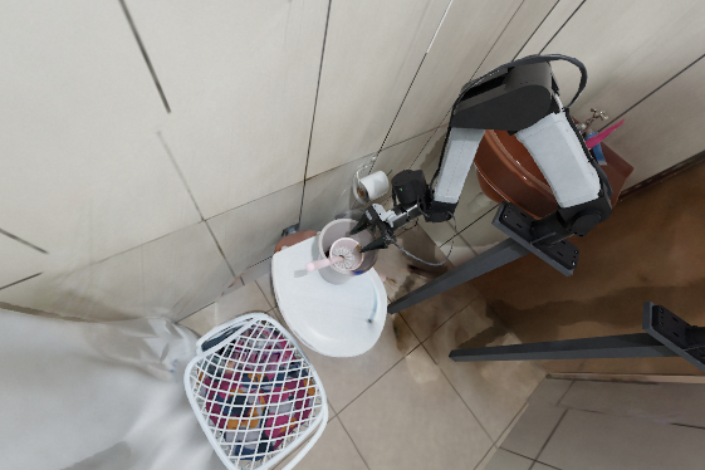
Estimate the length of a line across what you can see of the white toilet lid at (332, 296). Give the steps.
True size ≈ 43.8 cm
Opposite edges: (304, 240), (360, 353)
Apparent size = √((360 − 304)² + (353 − 240)²) = 126 px
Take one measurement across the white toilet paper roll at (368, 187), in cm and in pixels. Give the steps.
True size ≈ 13.6 cm
Opposite edges: (354, 195), (388, 178)
Apparent size = √((388 − 354)² + (195 − 178)²) = 38 px
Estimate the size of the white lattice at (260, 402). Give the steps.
True size ≈ 47.7 cm
Opposite edges: (216, 328), (297, 463)
Apparent size = √((297 − 216)² + (463 − 328)²) = 157 px
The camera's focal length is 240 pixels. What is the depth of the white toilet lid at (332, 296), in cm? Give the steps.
Depth = focal length × true size ÷ apparent size = 240 × 43.8 ÷ 126 = 83.4 cm
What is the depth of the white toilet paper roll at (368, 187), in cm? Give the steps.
Depth = focal length × true size ÷ apparent size = 240 × 13.6 ÷ 38 = 85.9 cm
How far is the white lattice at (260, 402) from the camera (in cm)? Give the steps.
Depth = focal length × true size ÷ apparent size = 240 × 47.7 ÷ 157 = 72.9 cm
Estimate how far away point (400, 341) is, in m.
1.257
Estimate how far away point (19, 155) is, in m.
0.319
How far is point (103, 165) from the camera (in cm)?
38.7
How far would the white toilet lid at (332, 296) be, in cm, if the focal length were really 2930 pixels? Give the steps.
Depth = focal length × true size ÷ apparent size = 2930 × 43.8 ÷ 126 = 1018.5 cm
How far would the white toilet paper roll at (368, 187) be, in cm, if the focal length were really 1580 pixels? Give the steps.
Depth = focal length × true size ÷ apparent size = 1580 × 13.6 ÷ 38 = 565.5 cm
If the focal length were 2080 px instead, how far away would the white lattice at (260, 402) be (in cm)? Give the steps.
Depth = focal length × true size ÷ apparent size = 2080 × 47.7 ÷ 157 = 631.9 cm
